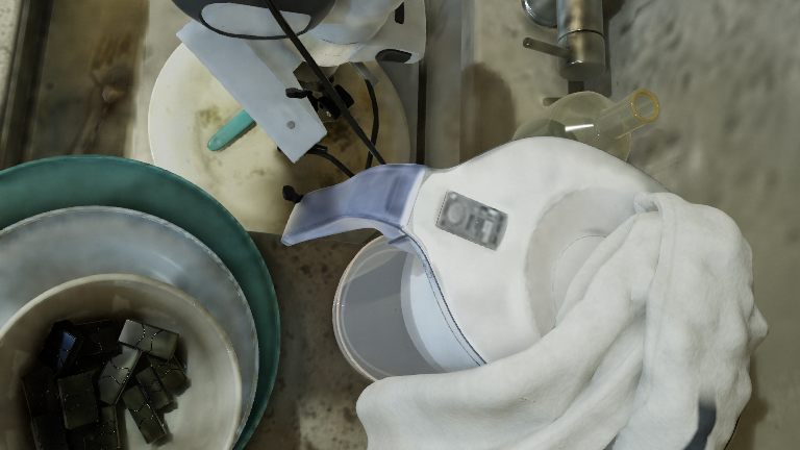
Estimate the small dark block seen at (63,344)'s real width, not how big it looks in the image. Use a full sentence.
A grasp on the small dark block seen at (63,344) requires a jaw opening of about 0.9 inches.
how long is the small dark block seen at (63,344)
Use a full sentence.
The length of the small dark block seen at (63,344) is about 1.3 inches.
How far is the water filter pitcher seen at (388,314) from me, looking through this camera? Use a full sentence.
Looking through the camera, the water filter pitcher seen at (388,314) is about 18.9 inches away.
